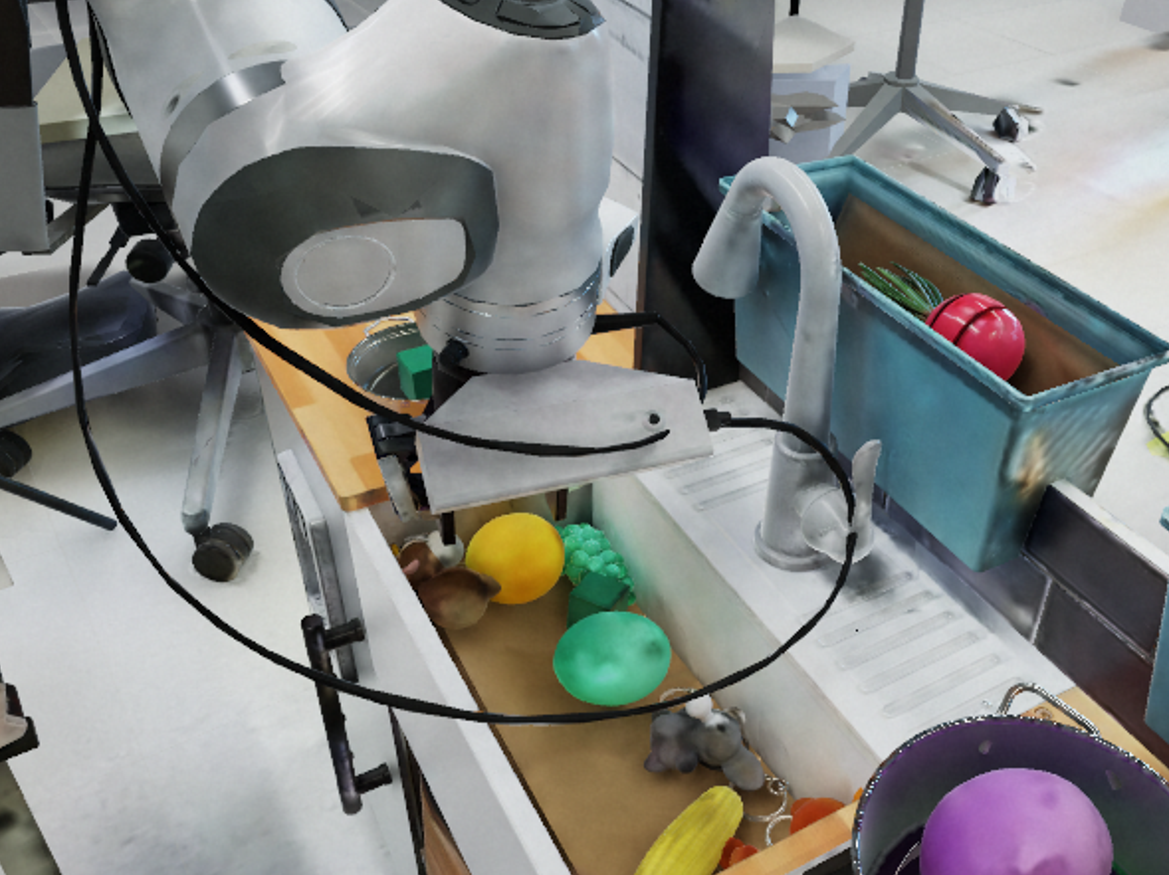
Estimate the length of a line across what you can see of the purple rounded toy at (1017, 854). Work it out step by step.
True span: about 6.9 cm
Opposite edges: (919, 851), (1113, 857)
Apparent span = sqrt((1113 - 919)^2 + (857 - 851)^2) = 194 px
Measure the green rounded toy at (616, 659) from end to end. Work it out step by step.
True span: about 6.6 cm
Opposite edges: (553, 659), (669, 659)
Apparent span = 669 - 553 = 116 px
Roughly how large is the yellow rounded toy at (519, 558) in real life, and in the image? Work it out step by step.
True span: about 5.7 cm
Opposite edges: (492, 520), (544, 593)
Apparent span = sqrt((544 - 492)^2 + (593 - 520)^2) = 90 px
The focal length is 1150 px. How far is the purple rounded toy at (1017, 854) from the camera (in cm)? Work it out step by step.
Distance from the camera = focal length * true span / apparent span = 1150 * 6.9 / 194 = 40.9 cm
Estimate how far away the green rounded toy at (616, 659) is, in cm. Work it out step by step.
Distance from the camera = focal length * true span / apparent span = 1150 * 6.6 / 116 = 65.4 cm
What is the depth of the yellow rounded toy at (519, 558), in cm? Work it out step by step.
Distance from the camera = focal length * true span / apparent span = 1150 * 5.7 / 90 = 72.8 cm
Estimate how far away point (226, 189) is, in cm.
40.3
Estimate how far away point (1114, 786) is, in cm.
43.6
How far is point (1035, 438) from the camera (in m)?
0.533
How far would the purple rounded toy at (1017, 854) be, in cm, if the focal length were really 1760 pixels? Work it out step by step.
Distance from the camera = focal length * true span / apparent span = 1760 * 6.9 / 194 = 62.6 cm
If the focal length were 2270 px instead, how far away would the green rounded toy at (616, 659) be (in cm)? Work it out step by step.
Distance from the camera = focal length * true span / apparent span = 2270 * 6.6 / 116 = 129.2 cm
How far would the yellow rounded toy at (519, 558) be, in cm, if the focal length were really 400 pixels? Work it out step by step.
Distance from the camera = focal length * true span / apparent span = 400 * 5.7 / 90 = 25.3 cm
